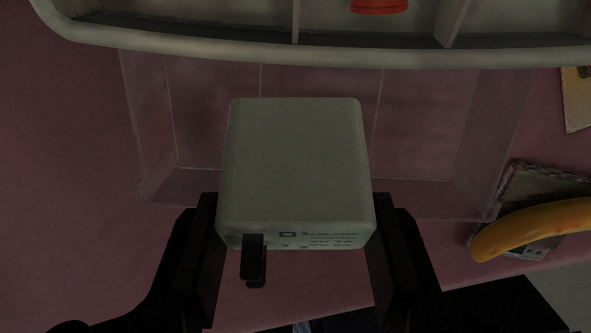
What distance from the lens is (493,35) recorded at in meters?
0.13

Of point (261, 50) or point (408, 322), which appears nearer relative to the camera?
point (408, 322)

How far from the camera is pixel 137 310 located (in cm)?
7.5

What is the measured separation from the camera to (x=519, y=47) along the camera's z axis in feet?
0.39

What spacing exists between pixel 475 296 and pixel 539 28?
1.904 feet

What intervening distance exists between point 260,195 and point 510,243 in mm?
366

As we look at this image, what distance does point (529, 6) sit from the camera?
0.415 feet

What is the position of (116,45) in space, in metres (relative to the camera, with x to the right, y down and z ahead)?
(-0.067, -0.045, 0.120)

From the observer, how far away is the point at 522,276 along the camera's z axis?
58.3cm

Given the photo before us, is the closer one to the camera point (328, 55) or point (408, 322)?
point (408, 322)

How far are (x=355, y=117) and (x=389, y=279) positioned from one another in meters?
0.06

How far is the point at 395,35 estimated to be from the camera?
5.17 inches

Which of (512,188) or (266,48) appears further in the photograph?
(512,188)

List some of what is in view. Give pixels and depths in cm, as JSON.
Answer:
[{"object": "small white block", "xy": [293, 183], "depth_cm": 9.9}, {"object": "yellow banana", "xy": [495, 236], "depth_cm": 36.1}]

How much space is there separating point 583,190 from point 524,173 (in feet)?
0.24

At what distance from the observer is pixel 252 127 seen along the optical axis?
11.0cm

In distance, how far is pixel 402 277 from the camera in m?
0.08

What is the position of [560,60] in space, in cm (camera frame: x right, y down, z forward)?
(9.8, -3.9, 11.8)
